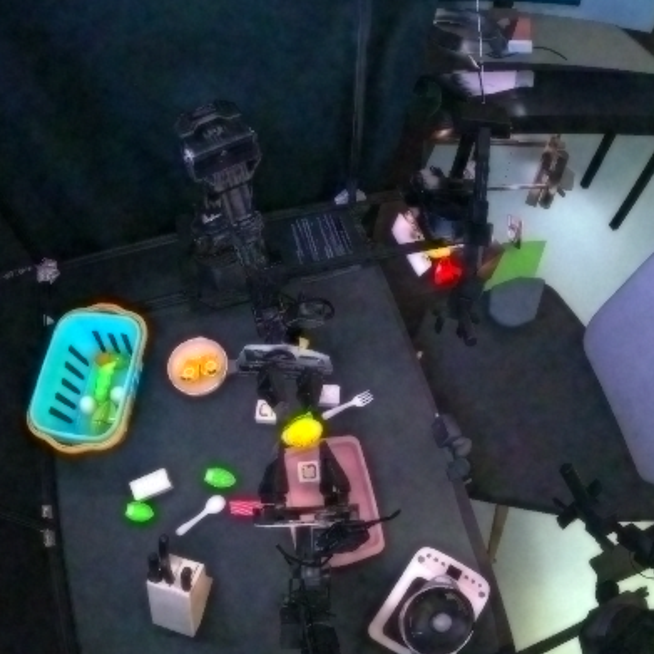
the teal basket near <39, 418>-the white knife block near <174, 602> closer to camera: The white knife block.
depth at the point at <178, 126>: 61.8cm.
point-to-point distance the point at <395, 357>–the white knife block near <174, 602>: 60.8cm.
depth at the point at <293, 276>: 105.7cm.
